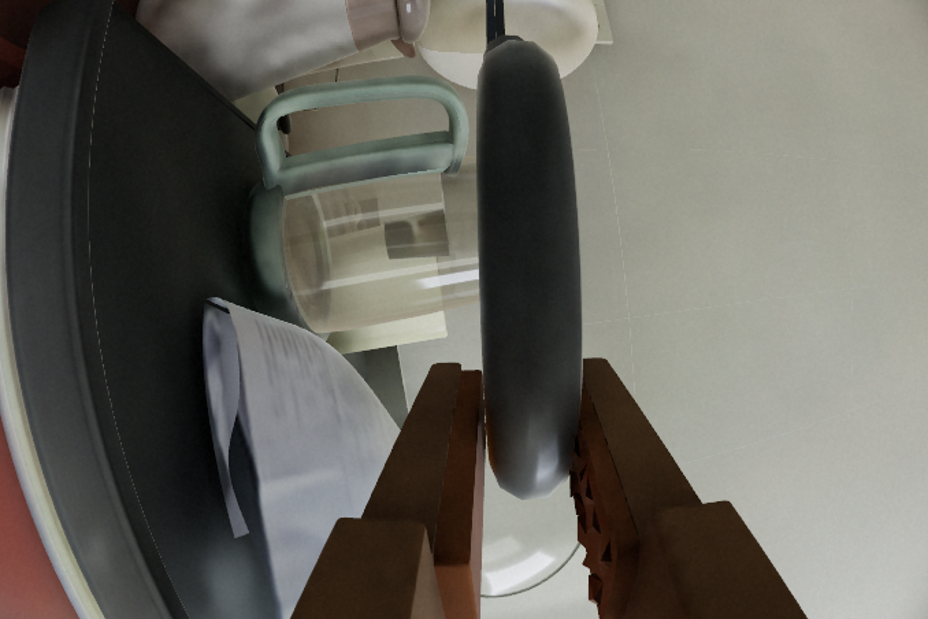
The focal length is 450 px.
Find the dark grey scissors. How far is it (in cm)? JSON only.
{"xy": [529, 400], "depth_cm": 4.7}
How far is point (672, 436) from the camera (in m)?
0.82
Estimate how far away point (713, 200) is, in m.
0.77
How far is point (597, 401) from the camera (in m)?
0.05
